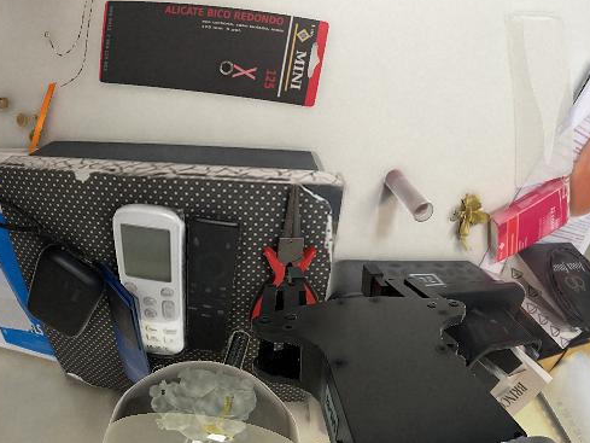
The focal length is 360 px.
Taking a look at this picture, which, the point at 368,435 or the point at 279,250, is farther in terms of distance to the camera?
the point at 279,250

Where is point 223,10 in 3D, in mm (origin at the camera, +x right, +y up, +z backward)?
(-56, 169, -250)

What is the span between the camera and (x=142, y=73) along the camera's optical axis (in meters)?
0.27

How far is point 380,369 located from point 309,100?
24.2 cm

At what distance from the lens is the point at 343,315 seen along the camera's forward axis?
0.457 ft

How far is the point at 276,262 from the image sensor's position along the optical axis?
0.25m

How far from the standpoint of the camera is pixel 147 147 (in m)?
0.29

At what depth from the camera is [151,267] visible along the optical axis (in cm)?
22.8

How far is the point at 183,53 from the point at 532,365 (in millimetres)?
416

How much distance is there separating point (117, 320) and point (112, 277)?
5.1cm

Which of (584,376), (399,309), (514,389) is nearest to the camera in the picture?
(399,309)

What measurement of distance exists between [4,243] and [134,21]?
0.797ft

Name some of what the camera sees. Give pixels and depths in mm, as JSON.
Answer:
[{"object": "printed sheets", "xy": [584, 115], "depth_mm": 318}, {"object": "white bottle", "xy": [574, 378], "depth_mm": 304}, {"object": "clear plastic packaging", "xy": [549, 77], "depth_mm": 286}, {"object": "white remote control", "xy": [153, 248], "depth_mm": 221}, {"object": "translucent rounded container", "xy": [192, 378], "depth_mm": 221}]

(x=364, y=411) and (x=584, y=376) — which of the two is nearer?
(x=364, y=411)

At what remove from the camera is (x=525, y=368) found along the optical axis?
0.27 m

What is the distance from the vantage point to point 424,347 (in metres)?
0.11

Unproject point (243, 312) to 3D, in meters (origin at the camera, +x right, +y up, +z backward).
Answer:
(-0.041, -0.074, -0.283)

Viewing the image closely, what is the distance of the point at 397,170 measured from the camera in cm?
33.0
